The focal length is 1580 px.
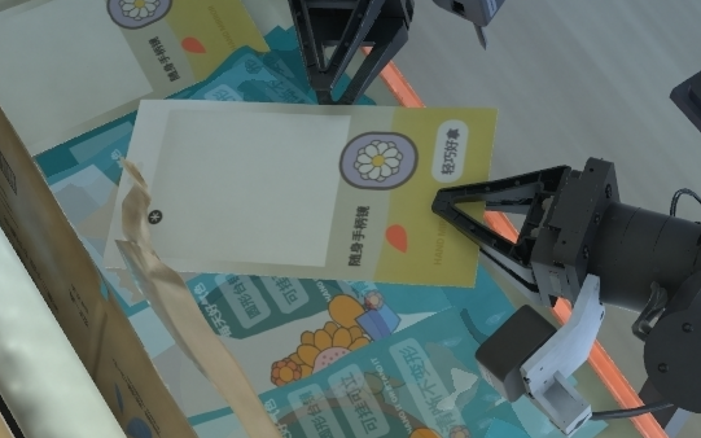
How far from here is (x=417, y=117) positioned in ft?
3.113

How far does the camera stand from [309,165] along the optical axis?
95.0 cm

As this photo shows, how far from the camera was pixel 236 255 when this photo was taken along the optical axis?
93.4cm

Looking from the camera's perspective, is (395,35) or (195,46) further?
(195,46)

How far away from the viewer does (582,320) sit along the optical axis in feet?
2.774

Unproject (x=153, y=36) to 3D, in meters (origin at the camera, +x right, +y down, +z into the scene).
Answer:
(-0.140, -0.130, 1.130)

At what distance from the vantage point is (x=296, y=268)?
3.028ft

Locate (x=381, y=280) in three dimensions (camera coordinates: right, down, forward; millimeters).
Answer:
(18, 35, 907)

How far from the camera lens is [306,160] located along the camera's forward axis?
952 mm

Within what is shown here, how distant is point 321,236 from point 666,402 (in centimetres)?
24.1

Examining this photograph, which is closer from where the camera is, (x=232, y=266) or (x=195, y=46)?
(x=232, y=266)

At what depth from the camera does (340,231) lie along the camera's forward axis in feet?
3.034

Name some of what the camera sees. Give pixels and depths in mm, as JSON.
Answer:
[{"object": "yellow mirror package", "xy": [264, 191], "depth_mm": 949}]

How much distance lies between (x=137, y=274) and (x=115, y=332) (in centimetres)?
9.6

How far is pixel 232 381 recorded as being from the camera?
2.374 feet

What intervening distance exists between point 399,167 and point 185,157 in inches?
5.31

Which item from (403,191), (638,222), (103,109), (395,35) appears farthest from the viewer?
(103,109)

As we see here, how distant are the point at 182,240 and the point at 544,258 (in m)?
0.229
